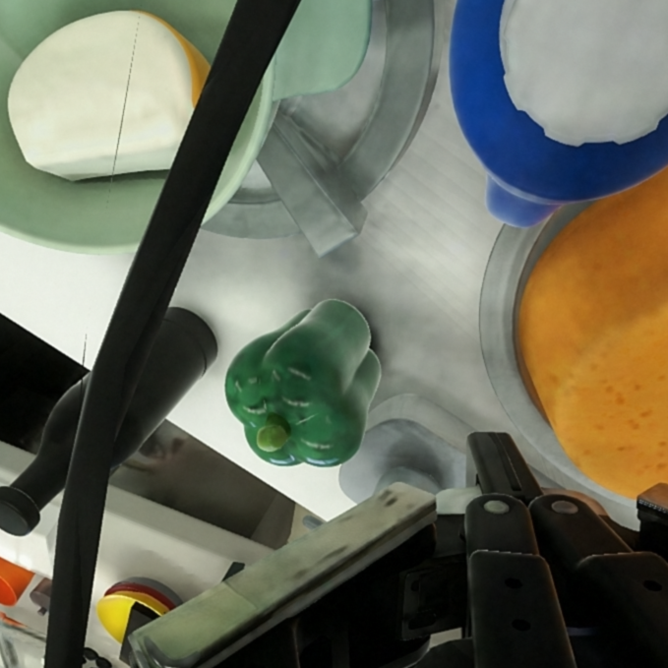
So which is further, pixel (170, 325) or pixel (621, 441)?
pixel (170, 325)

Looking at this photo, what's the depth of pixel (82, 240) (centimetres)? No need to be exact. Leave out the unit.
18

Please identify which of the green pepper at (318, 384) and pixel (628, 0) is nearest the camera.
pixel (628, 0)

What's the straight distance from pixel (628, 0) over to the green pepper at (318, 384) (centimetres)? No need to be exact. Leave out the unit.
15

